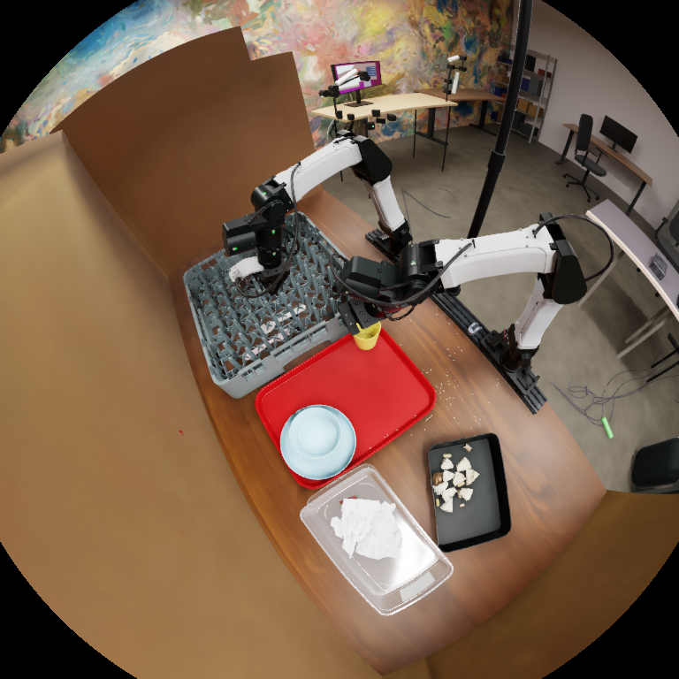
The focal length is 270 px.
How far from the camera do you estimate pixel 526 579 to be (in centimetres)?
38.4

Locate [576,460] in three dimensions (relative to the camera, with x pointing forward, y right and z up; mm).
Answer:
(510, 674, -343)

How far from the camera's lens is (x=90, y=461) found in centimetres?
22.3

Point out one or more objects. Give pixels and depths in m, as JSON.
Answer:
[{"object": "white crumpled tissue", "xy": [383, 538], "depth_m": 0.495}, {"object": "light blue bowl", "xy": [317, 423], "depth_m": 0.636}, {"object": "clear plastic bin", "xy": [393, 600], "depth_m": 0.387}, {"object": "grey dishwasher rack", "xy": [308, 339], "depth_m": 0.705}, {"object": "black bin", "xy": [492, 496], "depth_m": 0.518}]

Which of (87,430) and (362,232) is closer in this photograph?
(87,430)

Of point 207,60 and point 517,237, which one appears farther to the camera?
point 207,60

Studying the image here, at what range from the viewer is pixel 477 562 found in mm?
443

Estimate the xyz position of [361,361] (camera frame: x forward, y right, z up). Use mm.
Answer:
(726, 58, -58)

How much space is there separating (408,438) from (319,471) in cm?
22.9

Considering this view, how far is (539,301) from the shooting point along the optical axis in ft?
1.27

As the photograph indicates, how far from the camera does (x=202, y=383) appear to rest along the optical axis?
29.43 inches

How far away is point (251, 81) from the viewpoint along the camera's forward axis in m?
0.59

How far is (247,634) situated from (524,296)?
7.206 ft

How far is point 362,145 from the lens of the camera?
1.449 feet

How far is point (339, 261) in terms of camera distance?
2.718 ft

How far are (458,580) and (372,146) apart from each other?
99.9 centimetres

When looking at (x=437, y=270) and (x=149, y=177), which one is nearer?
(x=437, y=270)

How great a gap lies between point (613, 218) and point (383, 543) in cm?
216.3
